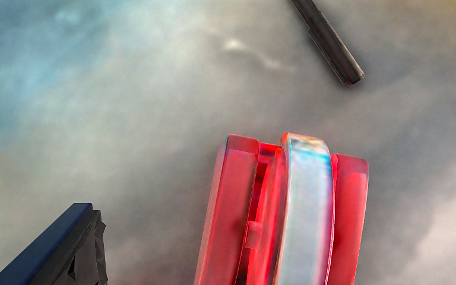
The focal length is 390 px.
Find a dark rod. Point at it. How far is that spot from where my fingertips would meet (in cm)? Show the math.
Where the fingertips would meet: pixel (303, 265), depth ≈ 7.8 cm
Dark rod: pixel (336, 46), depth ≈ 20.5 cm
Ahead = object depth − fingertip depth = 20.5 − 7.8 = 12.7 cm
Right of the fingertips ≈ 4.2 cm
Down from the fingertips ≈ -7.6 cm
Straight-line distance = √(ahead² + right² + down²) = √(12.7² + 4.2² + (-7.6)²) = 15.4 cm
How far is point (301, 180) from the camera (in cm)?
11.4
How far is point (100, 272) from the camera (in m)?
0.074
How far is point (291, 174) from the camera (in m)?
0.115
